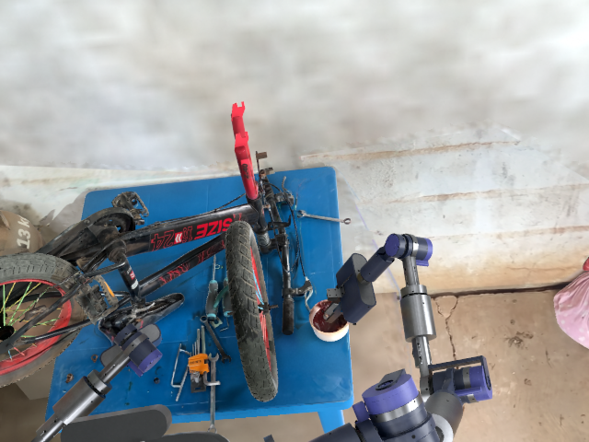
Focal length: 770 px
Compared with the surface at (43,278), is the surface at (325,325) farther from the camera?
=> yep
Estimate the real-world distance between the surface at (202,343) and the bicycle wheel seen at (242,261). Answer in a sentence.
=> I get 0.47 m.
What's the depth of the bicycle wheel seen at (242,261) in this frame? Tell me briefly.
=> 1.71 m.
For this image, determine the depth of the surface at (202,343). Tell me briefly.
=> 2.08 m, roughly.
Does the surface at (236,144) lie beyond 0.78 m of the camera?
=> yep
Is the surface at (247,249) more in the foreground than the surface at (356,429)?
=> nope
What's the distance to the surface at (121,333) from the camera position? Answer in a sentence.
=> It's 1.75 m away.
